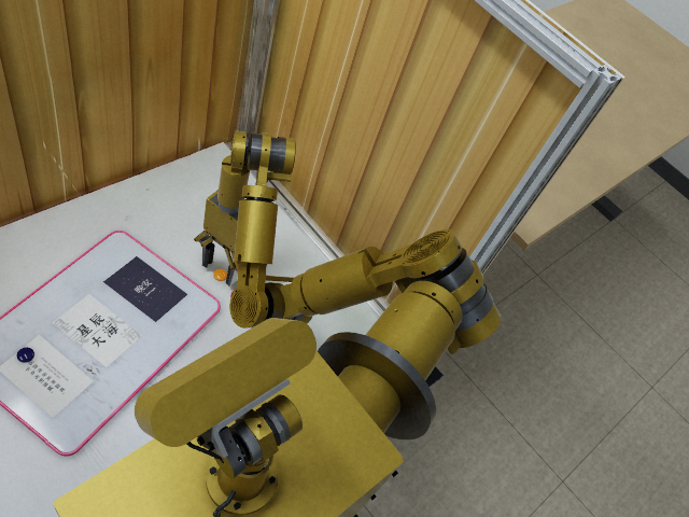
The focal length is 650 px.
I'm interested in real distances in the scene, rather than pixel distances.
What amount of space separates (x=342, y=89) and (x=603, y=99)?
0.58m

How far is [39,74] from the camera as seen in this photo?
45.35 inches

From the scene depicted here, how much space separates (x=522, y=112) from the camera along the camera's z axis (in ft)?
3.38

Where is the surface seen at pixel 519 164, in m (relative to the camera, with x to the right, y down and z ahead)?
(0.291, -0.157, 1.077)

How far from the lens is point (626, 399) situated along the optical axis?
2401 millimetres

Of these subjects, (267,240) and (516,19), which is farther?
(267,240)

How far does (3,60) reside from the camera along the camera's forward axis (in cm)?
108.8

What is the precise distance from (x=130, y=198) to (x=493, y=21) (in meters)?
0.89

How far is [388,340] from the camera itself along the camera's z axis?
0.84 meters

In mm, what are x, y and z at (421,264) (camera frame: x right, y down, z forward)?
(110, 8, 925)

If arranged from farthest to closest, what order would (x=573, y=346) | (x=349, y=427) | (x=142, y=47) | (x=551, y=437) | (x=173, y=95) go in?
(x=573, y=346), (x=551, y=437), (x=173, y=95), (x=142, y=47), (x=349, y=427)

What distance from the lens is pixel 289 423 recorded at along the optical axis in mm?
550

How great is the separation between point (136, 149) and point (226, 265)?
341mm

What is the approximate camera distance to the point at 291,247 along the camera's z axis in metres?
1.50

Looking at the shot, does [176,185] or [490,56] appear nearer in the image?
[490,56]

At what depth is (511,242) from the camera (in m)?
2.73

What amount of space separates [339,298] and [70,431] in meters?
0.55
